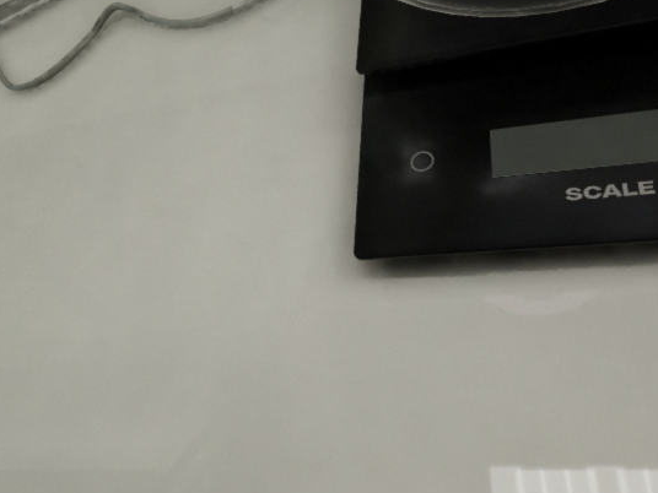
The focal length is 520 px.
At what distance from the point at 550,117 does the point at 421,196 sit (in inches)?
1.47

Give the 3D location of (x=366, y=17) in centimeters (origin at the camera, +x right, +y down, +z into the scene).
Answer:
(1.1, -6.4, 14.7)

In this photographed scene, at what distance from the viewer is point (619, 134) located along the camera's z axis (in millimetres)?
121

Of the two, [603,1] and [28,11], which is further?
[28,11]

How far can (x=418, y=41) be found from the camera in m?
0.138

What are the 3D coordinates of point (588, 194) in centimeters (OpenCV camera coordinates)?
(5.9, -1.2, 11.8)

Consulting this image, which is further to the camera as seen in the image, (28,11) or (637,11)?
(28,11)

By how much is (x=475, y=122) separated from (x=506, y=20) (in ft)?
0.084

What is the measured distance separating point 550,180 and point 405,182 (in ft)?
0.114

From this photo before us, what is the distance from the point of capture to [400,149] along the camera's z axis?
0.456ft

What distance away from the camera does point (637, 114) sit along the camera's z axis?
0.122 m

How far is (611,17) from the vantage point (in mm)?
122

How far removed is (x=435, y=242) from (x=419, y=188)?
1.6 cm

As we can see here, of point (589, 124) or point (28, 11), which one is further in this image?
point (28, 11)

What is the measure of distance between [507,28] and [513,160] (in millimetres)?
33

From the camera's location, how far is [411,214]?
130 millimetres

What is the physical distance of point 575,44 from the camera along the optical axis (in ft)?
0.445

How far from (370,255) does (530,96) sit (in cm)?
5.8

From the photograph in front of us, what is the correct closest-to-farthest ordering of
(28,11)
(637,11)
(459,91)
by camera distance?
(637,11), (459,91), (28,11)

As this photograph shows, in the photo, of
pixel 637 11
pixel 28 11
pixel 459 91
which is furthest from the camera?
pixel 28 11

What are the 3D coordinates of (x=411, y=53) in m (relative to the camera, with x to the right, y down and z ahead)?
(0.022, -0.050, 0.137)

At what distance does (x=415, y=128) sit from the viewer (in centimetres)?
14.0

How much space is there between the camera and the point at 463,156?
5.20 inches
